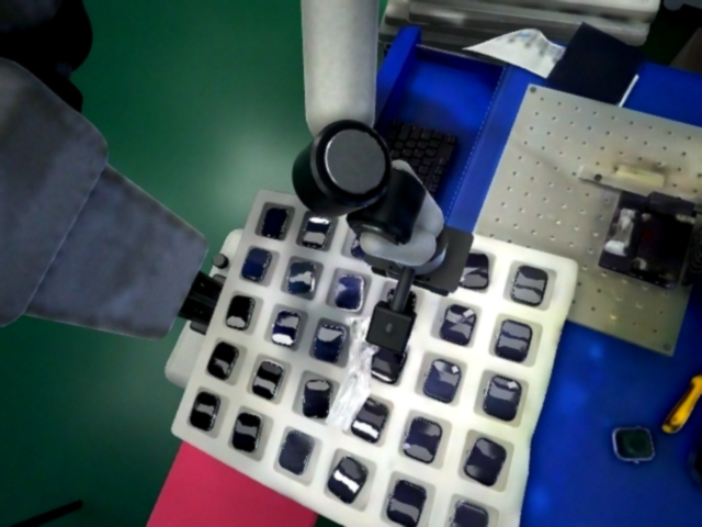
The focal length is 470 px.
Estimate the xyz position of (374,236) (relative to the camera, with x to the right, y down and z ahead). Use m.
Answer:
(0.019, -0.022, 0.384)

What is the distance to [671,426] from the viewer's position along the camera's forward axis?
556 mm

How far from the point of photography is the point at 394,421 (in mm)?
577

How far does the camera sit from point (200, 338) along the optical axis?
4.199ft

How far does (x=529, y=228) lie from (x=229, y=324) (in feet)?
1.478

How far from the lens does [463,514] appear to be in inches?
21.29

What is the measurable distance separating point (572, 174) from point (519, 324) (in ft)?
0.797

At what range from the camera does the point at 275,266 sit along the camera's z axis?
0.700 metres

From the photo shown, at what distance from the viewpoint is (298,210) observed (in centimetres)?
69.9

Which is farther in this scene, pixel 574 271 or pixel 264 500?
pixel 264 500

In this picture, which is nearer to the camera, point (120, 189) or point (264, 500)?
point (120, 189)

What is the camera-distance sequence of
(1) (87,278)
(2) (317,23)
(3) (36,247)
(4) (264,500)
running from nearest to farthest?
1. (2) (317,23)
2. (3) (36,247)
3. (1) (87,278)
4. (4) (264,500)

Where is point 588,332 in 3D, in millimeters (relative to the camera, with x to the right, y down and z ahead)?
(313, 90, 616)

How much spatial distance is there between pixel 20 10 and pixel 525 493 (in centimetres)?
68.8

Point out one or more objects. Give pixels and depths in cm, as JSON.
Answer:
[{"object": "perforated metal plate", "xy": [551, 222], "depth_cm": 65.2}, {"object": "black fixture", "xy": [669, 221], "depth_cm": 61.6}, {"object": "white tray", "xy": [472, 360], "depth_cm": 58.0}]

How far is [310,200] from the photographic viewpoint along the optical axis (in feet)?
1.167

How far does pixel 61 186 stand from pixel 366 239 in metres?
0.256

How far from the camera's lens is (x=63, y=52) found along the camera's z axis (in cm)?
38.2
